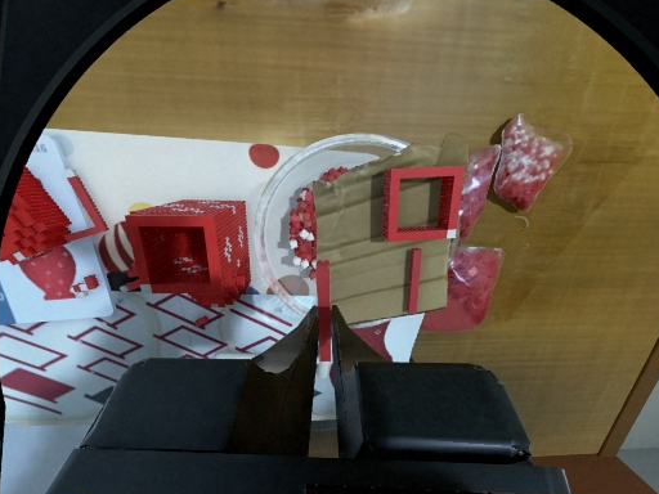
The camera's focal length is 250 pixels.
Of the two, pixel [267, 412] and the red hollow brick structure at [171, 250], the farther is the red hollow brick structure at [171, 250].
Out of the red square brick ring at [447, 201] and pixel [215, 311], closest to the camera is the red square brick ring at [447, 201].
In camera coordinates, pixel [173, 284] has a depth of 17.2 cm.
For pixel [165, 274] versus pixel [76, 207], the deeper object is pixel [76, 207].
